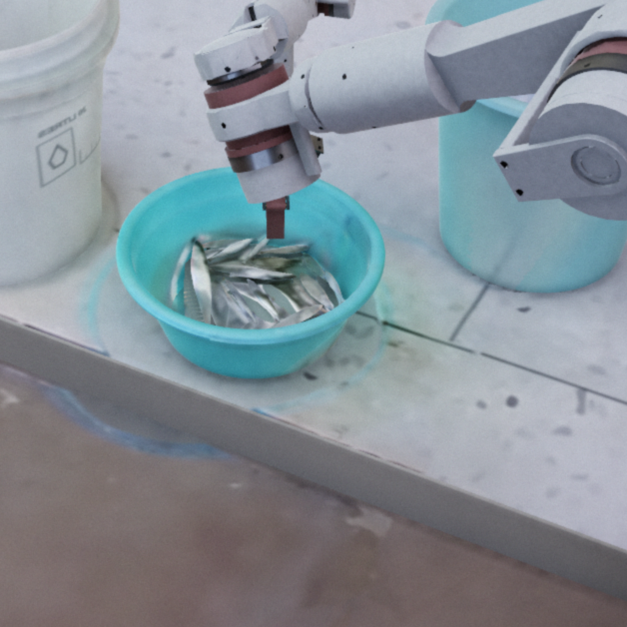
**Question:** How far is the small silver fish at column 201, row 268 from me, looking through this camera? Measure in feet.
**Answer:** The depth is 5.5 ft.

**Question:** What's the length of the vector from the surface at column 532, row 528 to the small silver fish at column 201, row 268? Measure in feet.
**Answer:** Looks like 1.7 ft.

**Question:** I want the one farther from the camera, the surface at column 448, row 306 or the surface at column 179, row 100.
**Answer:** The surface at column 179, row 100.

